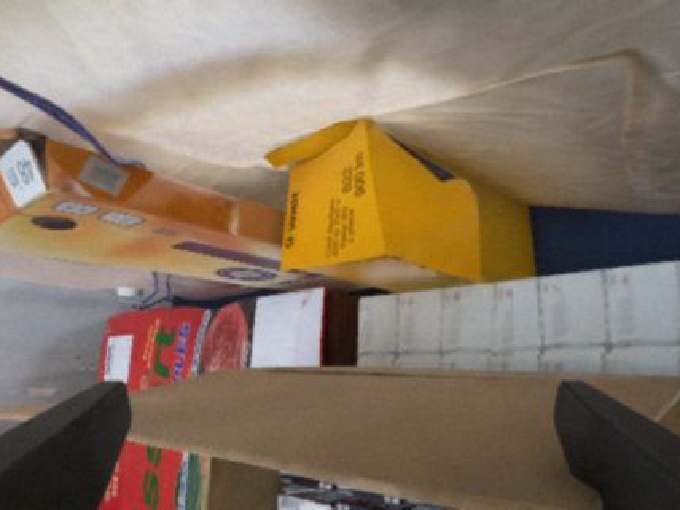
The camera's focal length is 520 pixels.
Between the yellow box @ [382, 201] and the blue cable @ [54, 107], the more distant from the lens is the yellow box.
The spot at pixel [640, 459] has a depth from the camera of 7.5cm.
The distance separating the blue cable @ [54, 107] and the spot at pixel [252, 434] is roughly 16.6cm.
